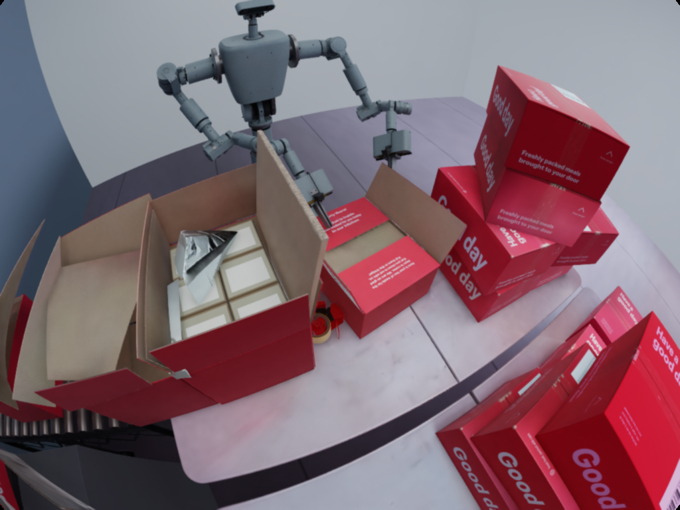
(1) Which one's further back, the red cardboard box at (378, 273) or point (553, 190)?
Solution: The red cardboard box at (378, 273) is farther.
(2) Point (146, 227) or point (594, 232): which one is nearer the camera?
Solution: Point (146, 227), by the look of it.
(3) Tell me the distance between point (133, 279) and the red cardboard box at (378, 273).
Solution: Around 71.3 cm, point to point.
